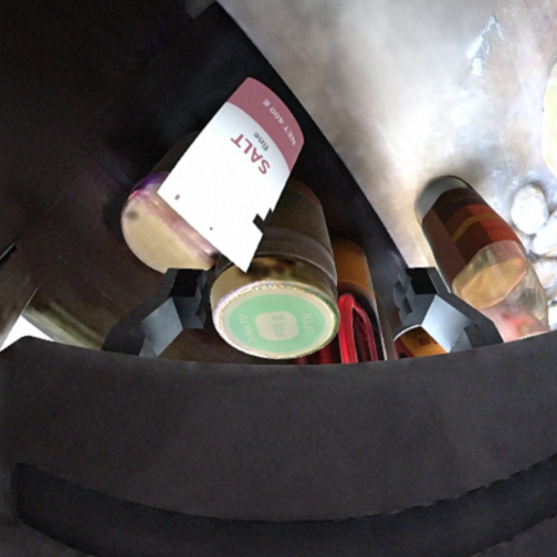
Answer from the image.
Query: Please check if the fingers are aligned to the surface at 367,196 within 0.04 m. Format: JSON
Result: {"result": false}
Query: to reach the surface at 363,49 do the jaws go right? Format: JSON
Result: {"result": true}
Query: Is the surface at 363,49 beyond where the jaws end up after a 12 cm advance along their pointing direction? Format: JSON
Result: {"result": true}
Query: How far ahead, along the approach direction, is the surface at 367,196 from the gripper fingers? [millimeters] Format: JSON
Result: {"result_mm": 172}
